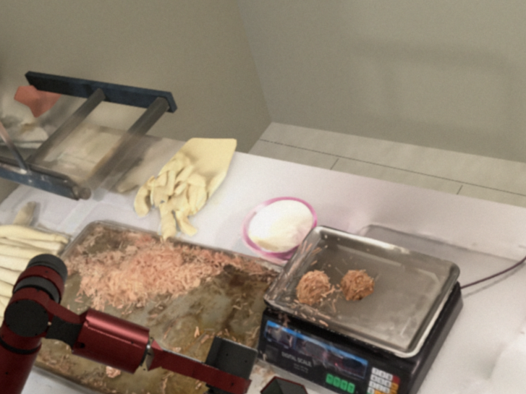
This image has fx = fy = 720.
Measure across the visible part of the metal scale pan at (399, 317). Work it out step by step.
Real span ≈ 33.3 cm
Edges: (290, 258), (438, 313)
Apparent span = sqrt((438 - 290)^2 + (313 - 258)^2) = 158 px
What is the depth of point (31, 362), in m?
1.107
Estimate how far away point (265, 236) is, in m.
1.652
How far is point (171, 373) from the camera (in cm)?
153.4
